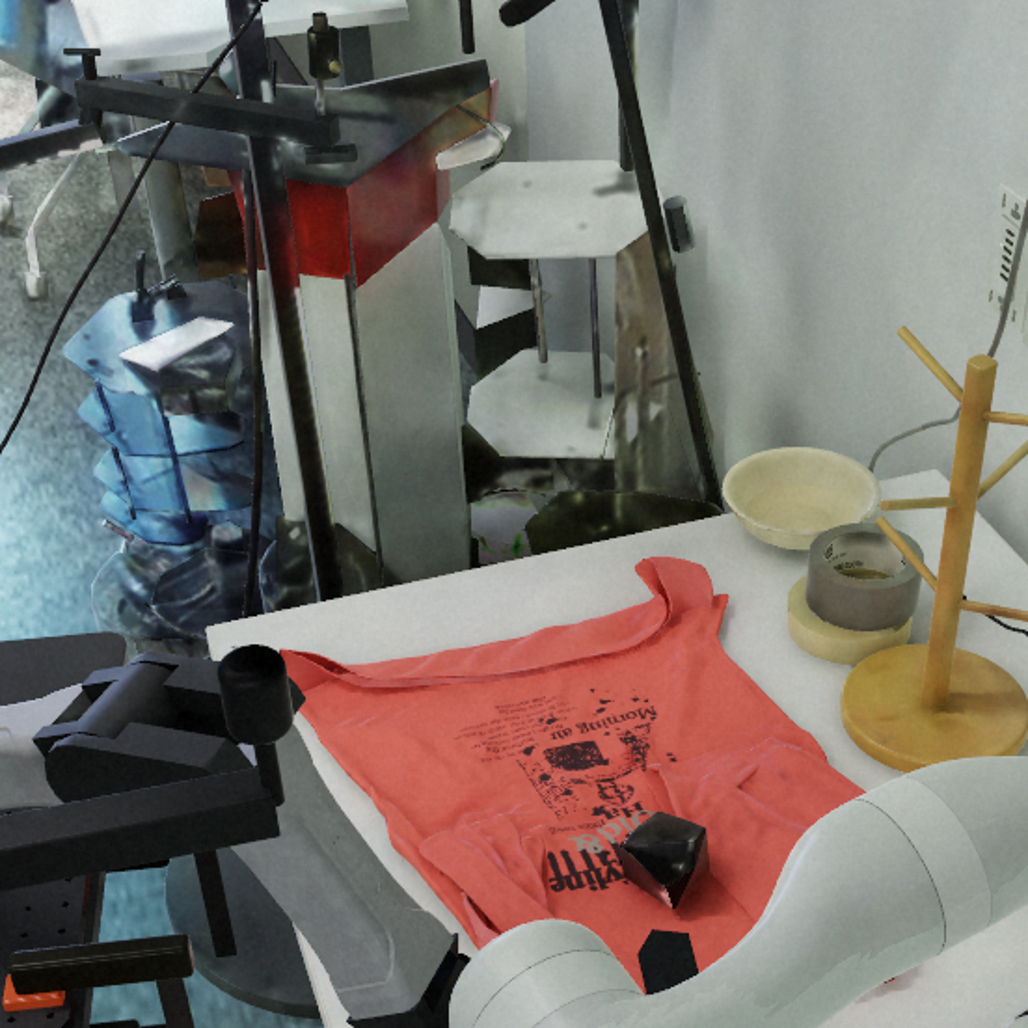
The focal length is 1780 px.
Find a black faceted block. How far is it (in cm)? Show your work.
Location: (658, 844)
Edge pixels: (638, 887), (692, 823)
Span in the image = √((692 - 638)² + (887 - 823)²) = 84 px
Actual span ≈ 6.5 cm
Distance from the camera = focal length · actual span / span in the image = 1780 · 6.5 / 84 = 137.7 cm
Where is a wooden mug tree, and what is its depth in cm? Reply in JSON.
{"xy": [928, 717], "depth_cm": 151.7}
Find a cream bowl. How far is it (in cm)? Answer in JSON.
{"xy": [775, 481], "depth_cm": 180.6}
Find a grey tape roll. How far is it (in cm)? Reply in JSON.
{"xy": [883, 604], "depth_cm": 157.5}
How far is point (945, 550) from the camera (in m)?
1.426
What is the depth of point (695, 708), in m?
1.549
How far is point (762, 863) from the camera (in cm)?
138.9
